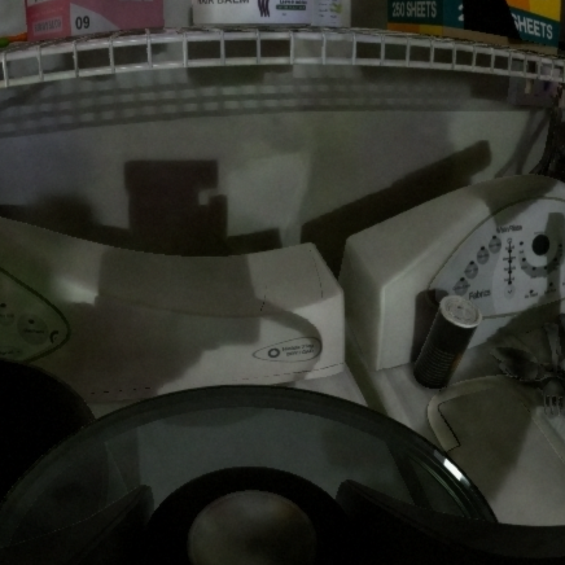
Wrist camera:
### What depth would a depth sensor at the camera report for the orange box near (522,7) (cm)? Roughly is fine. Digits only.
33

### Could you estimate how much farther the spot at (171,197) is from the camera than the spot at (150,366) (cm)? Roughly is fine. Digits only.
27

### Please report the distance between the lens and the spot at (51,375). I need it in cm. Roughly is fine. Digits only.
24

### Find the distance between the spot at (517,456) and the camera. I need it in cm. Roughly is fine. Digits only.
32

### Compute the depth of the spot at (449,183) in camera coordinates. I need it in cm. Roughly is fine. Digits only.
79

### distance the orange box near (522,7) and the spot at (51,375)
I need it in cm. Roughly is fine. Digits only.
55

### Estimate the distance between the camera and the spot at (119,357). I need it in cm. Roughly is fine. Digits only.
36

